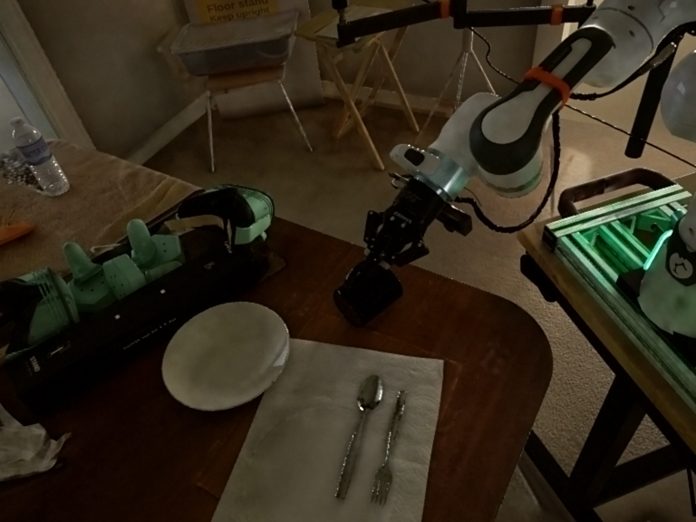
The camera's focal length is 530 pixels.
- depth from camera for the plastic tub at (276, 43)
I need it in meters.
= 2.484
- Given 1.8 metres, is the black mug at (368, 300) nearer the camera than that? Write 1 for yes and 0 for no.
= 1
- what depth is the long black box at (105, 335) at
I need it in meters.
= 0.903
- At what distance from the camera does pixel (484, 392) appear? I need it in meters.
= 0.827
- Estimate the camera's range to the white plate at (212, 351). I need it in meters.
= 0.932
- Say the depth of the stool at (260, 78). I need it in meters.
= 2.536
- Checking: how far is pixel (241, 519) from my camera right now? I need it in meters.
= 0.730
